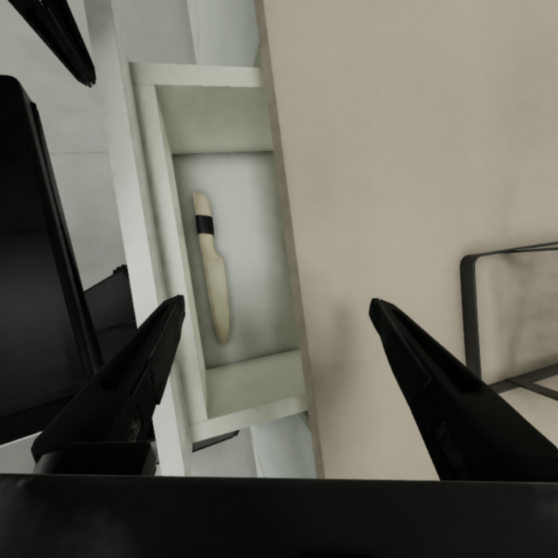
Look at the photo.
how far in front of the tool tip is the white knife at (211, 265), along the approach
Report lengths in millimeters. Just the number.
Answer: 198
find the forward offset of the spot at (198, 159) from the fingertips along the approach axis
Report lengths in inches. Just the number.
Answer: 11.0
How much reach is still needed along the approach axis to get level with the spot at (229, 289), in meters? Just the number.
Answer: 0.192
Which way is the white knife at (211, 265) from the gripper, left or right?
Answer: left
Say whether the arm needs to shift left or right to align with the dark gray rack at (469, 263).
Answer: right
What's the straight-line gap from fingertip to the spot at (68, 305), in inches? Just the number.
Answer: 6.2
